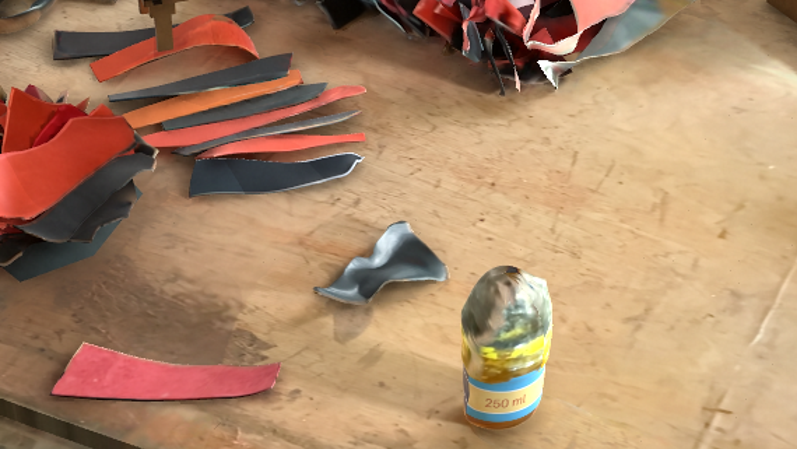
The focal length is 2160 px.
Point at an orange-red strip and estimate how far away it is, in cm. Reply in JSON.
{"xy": [204, 35], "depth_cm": 182.9}
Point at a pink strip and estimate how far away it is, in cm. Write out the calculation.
Pixel: (136, 378)
Opposite edges: (66, 369), (272, 388)
Span in pixels = √((272 - 66)² + (388 - 369)²) = 207 px
Real span ≈ 14.7 cm
Depth = focal length × real span / span in pixels = 2160 × 14.7 / 207 = 153.4 cm
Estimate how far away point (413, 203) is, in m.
1.69
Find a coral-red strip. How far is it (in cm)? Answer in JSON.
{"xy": [329, 97], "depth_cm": 178.4}
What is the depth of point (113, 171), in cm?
165.2
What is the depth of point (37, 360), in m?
1.53
